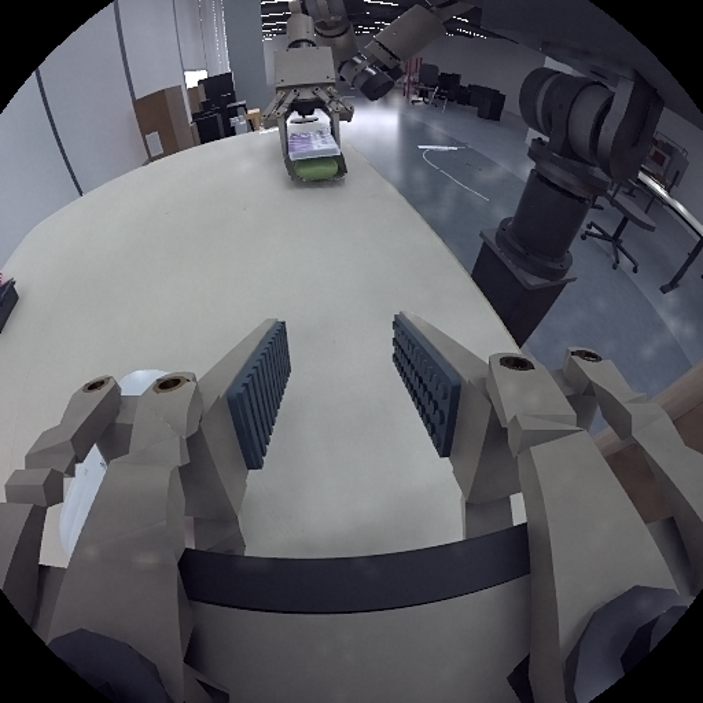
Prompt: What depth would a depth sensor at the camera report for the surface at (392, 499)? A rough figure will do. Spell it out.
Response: Twelve centimetres.

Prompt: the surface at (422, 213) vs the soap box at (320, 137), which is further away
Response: The surface at (422, 213).

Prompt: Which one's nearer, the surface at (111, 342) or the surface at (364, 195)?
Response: The surface at (111, 342).

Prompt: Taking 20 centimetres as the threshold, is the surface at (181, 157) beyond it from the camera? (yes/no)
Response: Yes.

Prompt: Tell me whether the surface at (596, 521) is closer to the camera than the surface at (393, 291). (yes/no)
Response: Yes.

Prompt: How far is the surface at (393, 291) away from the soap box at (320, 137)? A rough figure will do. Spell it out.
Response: Twenty-six centimetres.

